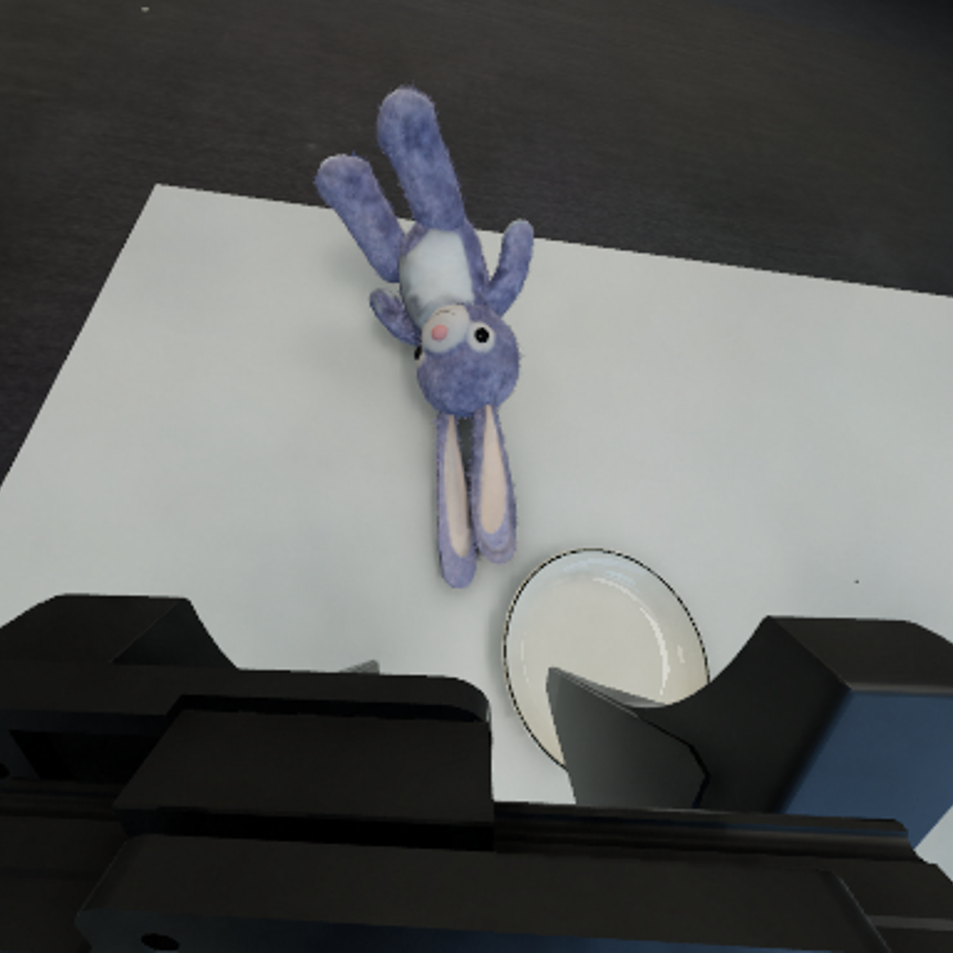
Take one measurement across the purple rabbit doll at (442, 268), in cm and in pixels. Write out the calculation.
Actual size ~ 35.7 cm
Edges: (386, 97), (518, 497)
Apparent size = sqrt((518 - 386)**2 + (497 - 97)**2) = 421 px
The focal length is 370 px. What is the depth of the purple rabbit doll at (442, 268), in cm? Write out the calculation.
Depth = focal length * actual size / apparent size = 370 * 35.7 / 421 = 31.4 cm
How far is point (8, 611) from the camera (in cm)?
29.8
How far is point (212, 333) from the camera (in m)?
0.419
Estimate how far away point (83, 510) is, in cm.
33.4
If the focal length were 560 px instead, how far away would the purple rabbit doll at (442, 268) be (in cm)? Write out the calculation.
Depth = focal length * actual size / apparent size = 560 * 35.7 / 421 = 47.5 cm
